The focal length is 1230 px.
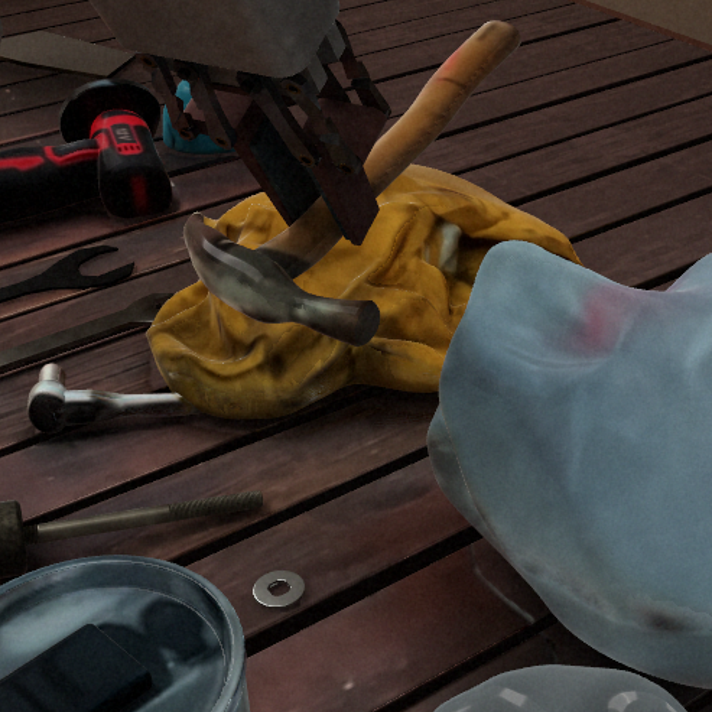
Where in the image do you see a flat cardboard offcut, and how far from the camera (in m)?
(15, 48), 1.282 m

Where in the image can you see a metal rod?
[7, 529]

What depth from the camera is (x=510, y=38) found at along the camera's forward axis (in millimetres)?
668

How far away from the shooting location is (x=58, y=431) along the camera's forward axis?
71.7cm

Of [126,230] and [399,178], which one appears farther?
[126,230]

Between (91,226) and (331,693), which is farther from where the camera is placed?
(91,226)

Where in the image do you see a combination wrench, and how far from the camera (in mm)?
(23,354), 782 mm

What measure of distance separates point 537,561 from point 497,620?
121 mm

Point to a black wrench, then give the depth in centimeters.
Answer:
(62, 267), 88.2 centimeters

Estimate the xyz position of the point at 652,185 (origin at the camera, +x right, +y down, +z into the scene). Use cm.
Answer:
(23.4, -13.5, 96.0)

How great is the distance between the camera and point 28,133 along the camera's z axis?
110.1 cm

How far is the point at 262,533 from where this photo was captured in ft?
2.095

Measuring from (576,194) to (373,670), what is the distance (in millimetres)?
505

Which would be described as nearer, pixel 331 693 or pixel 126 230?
pixel 331 693

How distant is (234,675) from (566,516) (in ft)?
0.535

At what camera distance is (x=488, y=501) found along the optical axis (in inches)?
19.19

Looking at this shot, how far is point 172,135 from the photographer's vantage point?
105.1cm

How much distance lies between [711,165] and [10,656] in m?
0.778

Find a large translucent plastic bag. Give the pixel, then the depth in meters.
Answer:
[594,413], 0.467 meters

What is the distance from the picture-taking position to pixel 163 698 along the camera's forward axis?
0.339 m

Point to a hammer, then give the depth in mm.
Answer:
(241, 276), 493 mm

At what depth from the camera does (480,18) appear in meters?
1.329

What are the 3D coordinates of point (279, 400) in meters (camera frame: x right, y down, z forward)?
(-0.043, 0.025, 0.698)
